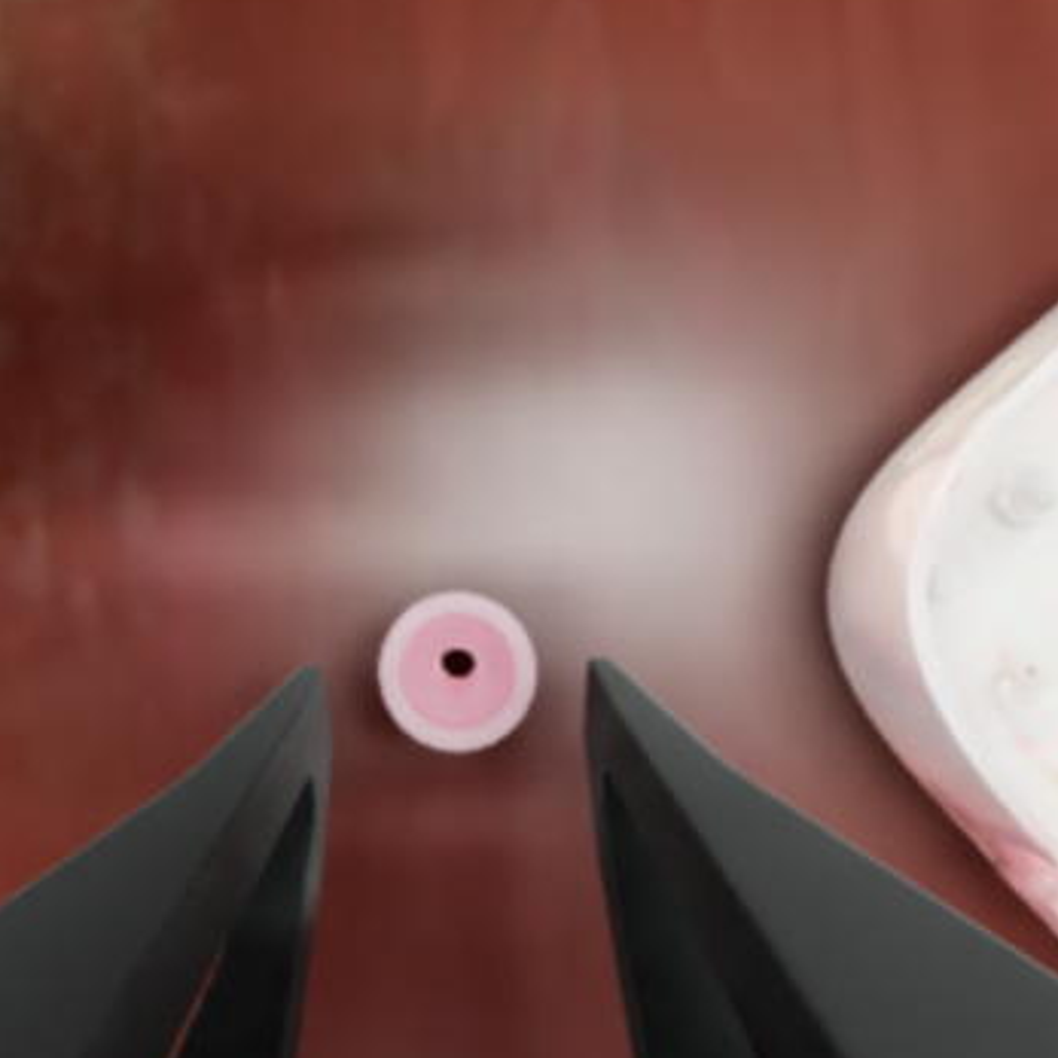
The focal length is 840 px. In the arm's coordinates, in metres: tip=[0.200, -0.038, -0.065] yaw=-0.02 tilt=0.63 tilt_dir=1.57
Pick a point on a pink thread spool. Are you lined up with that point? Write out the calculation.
Pink thread spool: pixel (474, 699)
Where the gripper would land, going straight down: (456, 690)
Offset right in the image ~ 0.002 m
Offset up in the image ~ -0.002 m
Image right, in the arm's axes = (cos(yaw), sin(yaw)) = (cos(-0.02), sin(-0.02)) = (1.000, -0.020)
Image up, in the arm's axes = (-sin(yaw), cos(yaw)) = (0.020, 1.000)
Move = offset right * image right + offset up * image up = 0.002 * (1.000, -0.020) + (-0.002) * (0.020, 1.000) = (0.002, -0.002) m
New position = tip + move = (0.200, -0.038) + (0.002, -0.002) = (0.202, -0.040) m
Length of the move = sqrt(0.002**2 + (-0.002)**2) = 0.003 m
Lined up (within 0.02 m)? 0.003 < 0.02, so yes
